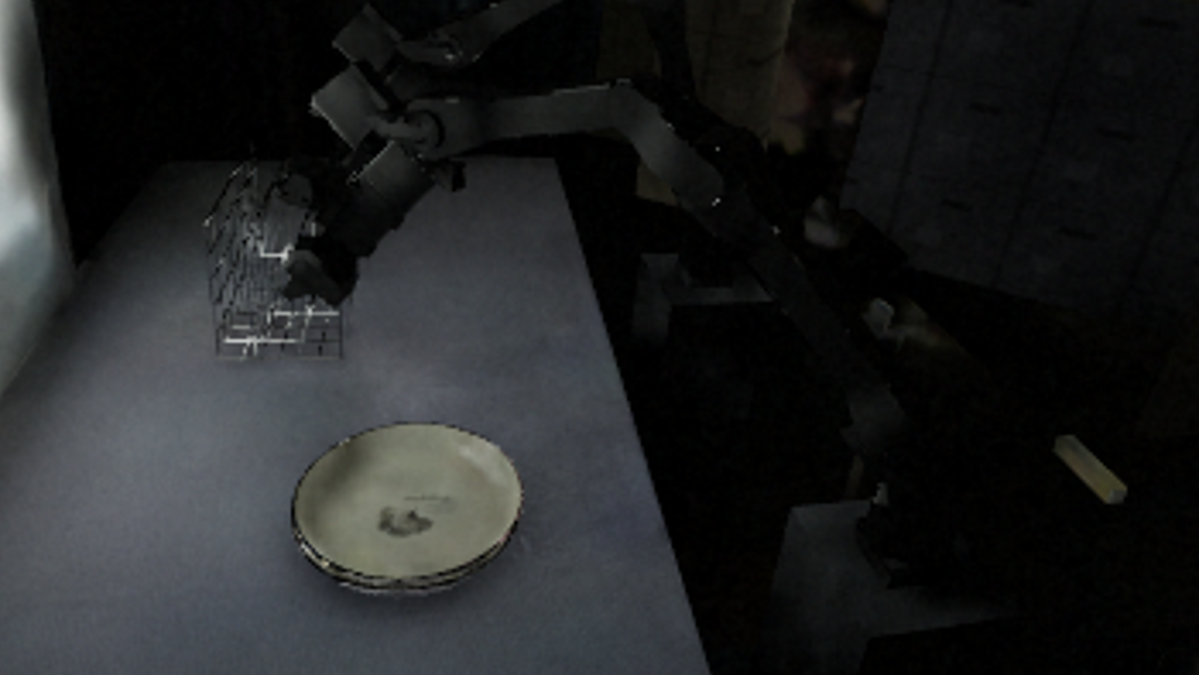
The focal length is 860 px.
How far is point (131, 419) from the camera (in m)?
0.792
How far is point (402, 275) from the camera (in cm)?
108.2
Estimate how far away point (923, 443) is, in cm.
64.3
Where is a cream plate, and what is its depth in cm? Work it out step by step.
Pixel: (354, 501)
Edge pixels: (292, 503), (524, 503)
Apparent size = 524 - 292 = 232 px
True size: about 18.1 cm
Distance from the camera = focal length * true size / apparent size = 860 * 18.1 / 232 = 67.1 cm
